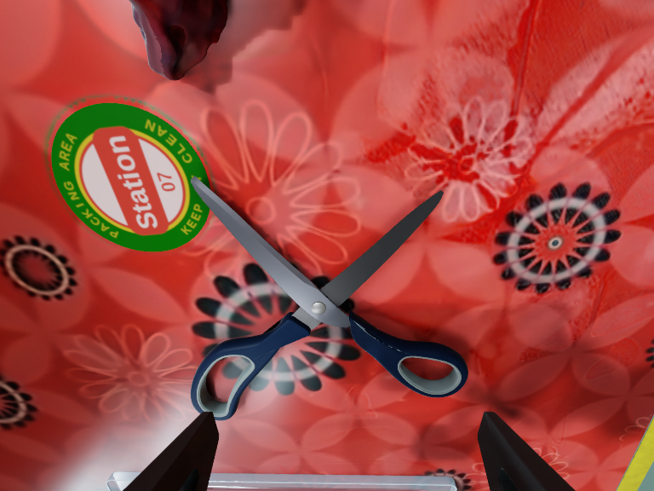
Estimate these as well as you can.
Input: Estimate the camera's range to the blue handled scissors @ [392, 354].
Options: 7.3 in | 10.6 in | 22.0 in | 15.2 in
Output: 7.3 in
Input: From the viewpoint of this shot, is the round green sticker @ [143, 210] under 3 in away?
Options: No | Yes
Output: No
Input: Between the blue handled scissors @ [392, 354] and the spot at [309, 367], what's the distance?
Options: 3.4 in | 1.5 in | 2.3 in | 1.0 in
Output: 2.3 in
Input: Guess how far the spot at [309, 367] is from the lens.
Options: 8.3 in | 2.0 in | 1.0 in | 4.1 in
Output: 8.3 in
Input: How much greater is the camera distance to the spot at [214, 280] than to the spot at [424, 123]?
Options: 3.8 in | 1.8 in | 8.4 in | 18.4 in
Output: 1.8 in
Input: What's the difference between how far the spot at [8, 242] is and how far the spot at [501, 128] is from the camera?
Options: 0.9 in | 0.3 in | 1.7 in | 0.5 in
Output: 1.7 in
Input: which is deeper the spot at [588, 242] or the spot at [301, 11]
Options: the spot at [588, 242] | the spot at [301, 11]
Output: the spot at [588, 242]
